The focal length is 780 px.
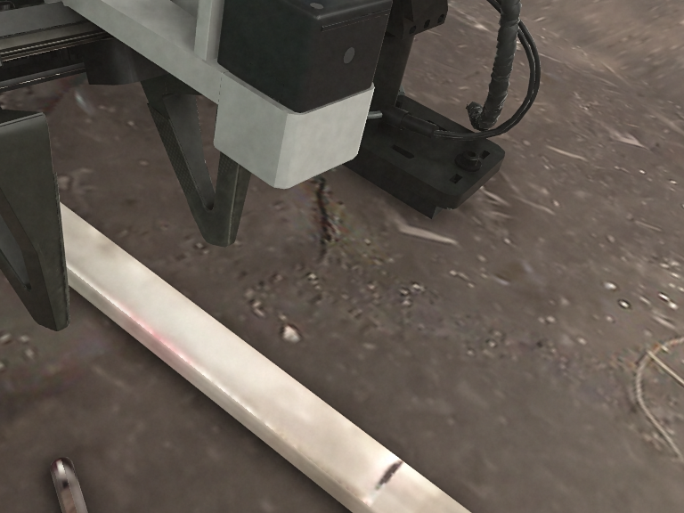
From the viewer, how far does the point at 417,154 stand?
44.8 cm

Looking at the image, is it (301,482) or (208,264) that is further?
(208,264)

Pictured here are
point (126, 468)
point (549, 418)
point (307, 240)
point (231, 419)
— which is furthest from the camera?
point (307, 240)

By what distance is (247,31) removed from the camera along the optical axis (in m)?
0.180

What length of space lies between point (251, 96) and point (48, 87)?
30.6 cm

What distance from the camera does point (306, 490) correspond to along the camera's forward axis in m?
0.304

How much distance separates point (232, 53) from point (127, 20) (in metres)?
0.032

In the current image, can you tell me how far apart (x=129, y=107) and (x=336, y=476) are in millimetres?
260

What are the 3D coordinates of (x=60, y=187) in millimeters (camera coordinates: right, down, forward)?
(-142, -35, 392)

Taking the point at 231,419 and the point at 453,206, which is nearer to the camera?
the point at 231,419

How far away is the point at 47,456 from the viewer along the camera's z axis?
291mm

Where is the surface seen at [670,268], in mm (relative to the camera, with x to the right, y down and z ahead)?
(192, 7, 458)

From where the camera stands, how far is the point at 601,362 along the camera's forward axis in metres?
0.387

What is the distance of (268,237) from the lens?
402 millimetres

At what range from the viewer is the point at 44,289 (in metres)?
0.240

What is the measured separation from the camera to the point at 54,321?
248 mm

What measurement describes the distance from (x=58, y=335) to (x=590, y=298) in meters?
0.271
